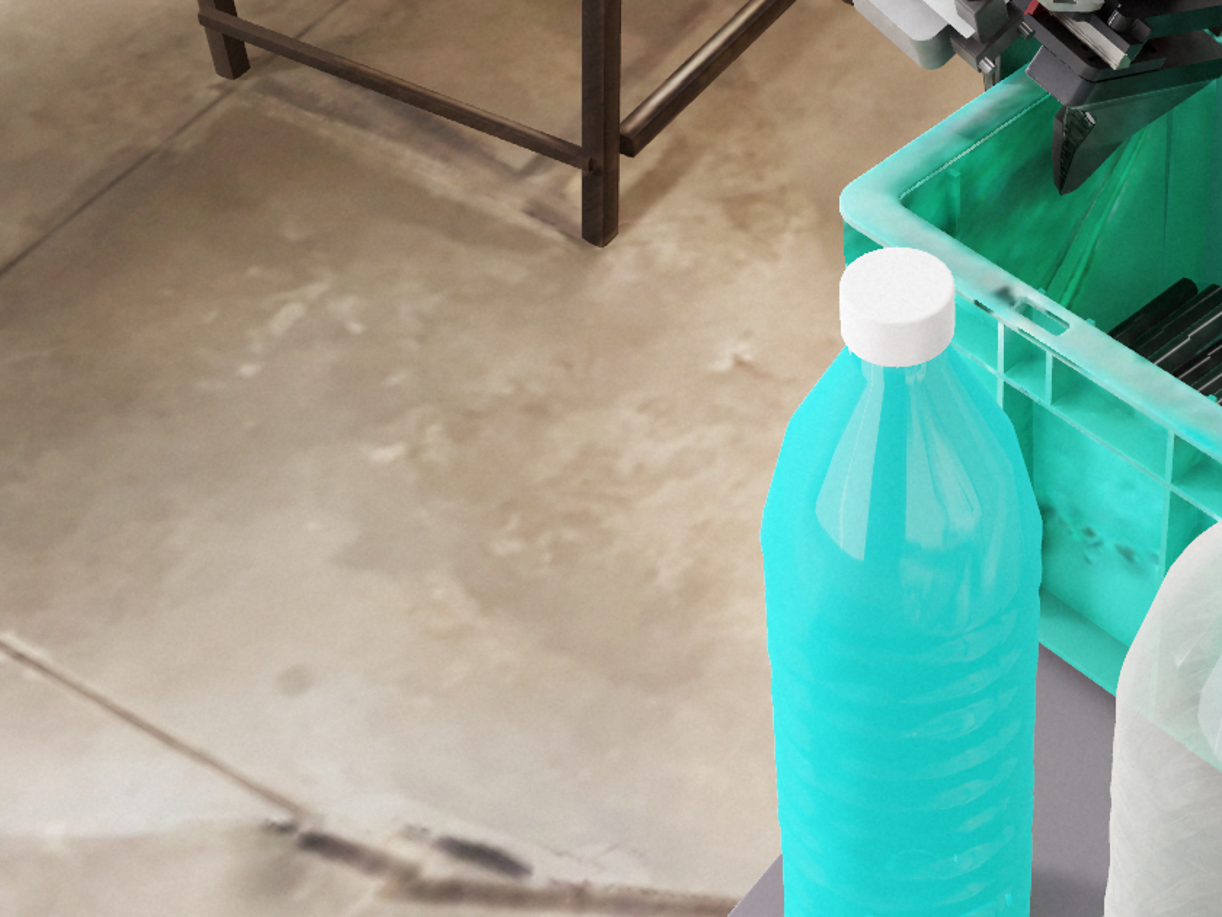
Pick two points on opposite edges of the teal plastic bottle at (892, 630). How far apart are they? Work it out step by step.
Real size ≈ 7.8 cm
Endpoints: (767, 630), (1038, 630)
Size in pixels = 1038 - 767 = 271 px
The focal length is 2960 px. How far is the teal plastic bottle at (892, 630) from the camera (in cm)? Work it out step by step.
Depth = focal length · real size / size in pixels = 2960 · 7.8 / 271 = 85.2 cm
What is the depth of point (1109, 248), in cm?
113.9
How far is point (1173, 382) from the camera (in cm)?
95.1
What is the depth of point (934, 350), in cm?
78.3
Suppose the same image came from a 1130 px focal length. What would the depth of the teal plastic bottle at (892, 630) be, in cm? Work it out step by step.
Depth = focal length · real size / size in pixels = 1130 · 7.8 / 271 = 32.5 cm
